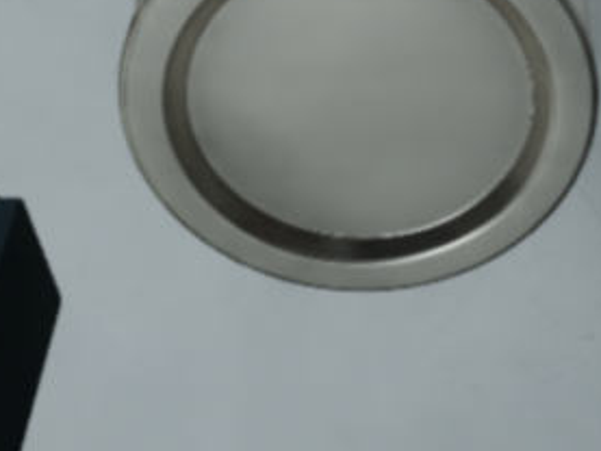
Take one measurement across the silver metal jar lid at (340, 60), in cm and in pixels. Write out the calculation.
True span ≈ 6.7 cm
Edge pixels: (121, 60), (593, 60)
Span in the image = 593 - 121 = 472 px
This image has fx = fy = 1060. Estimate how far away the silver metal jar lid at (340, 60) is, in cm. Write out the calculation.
Distance from the camera = focal length × true span / span in the image = 1060 × 6.7 / 472 = 15.0 cm
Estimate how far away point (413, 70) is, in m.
0.156
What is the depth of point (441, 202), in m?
0.170
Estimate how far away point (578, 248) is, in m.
0.313
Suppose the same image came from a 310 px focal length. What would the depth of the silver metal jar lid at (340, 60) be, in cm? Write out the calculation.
Distance from the camera = focal length × true span / span in the image = 310 × 6.7 / 472 = 4.4 cm
